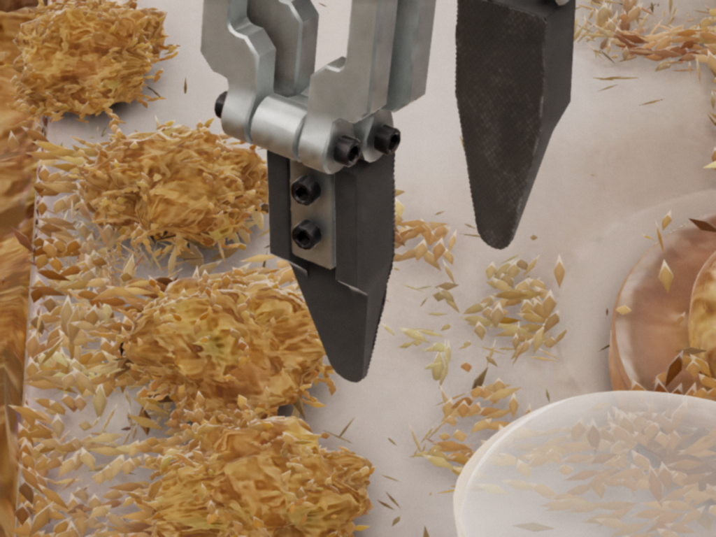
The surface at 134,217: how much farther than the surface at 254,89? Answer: About 23.5 cm.
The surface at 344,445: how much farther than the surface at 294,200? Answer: About 16.4 cm.
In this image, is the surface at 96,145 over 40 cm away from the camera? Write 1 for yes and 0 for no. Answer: 1
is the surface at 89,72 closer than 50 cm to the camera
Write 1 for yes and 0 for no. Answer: 0
